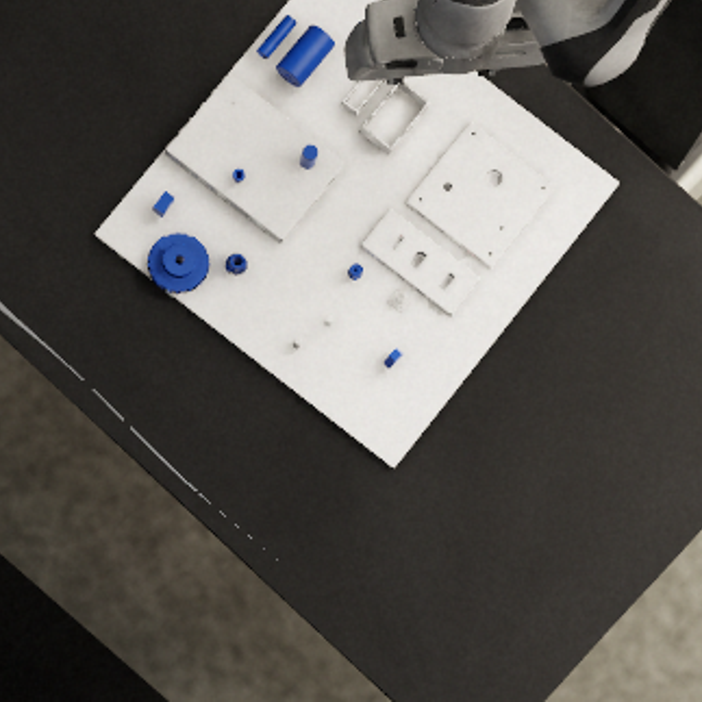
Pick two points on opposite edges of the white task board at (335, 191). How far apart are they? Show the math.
True size ≈ 38.1 cm
Edges: (211, 95), (506, 325)
Size in the image = sqrt((506 - 211)^2 + (325 - 95)^2) = 374 px
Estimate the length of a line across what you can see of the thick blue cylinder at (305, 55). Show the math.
True size ≈ 6.5 cm
Edges: (285, 80), (326, 31)
Size in the image = sqrt((326 - 285)^2 + (80 - 31)^2) = 64 px
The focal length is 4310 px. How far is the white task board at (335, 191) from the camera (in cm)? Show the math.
Distance = focal length * true size / size in the image = 4310 * 38.1 / 374 = 439.1 cm
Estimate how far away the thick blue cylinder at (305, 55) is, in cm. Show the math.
Distance = focal length * true size / size in the image = 4310 * 6.5 / 64 = 437.7 cm
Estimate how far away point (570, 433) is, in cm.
436.6
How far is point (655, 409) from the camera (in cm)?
438.5
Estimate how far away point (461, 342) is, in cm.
436.9
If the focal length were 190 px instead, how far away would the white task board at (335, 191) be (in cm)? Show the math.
Distance = focal length * true size / size in the image = 190 * 38.1 / 374 = 19.4 cm
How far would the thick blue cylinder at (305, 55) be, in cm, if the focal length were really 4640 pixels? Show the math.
Distance = focal length * true size / size in the image = 4640 * 6.5 / 64 = 471.2 cm
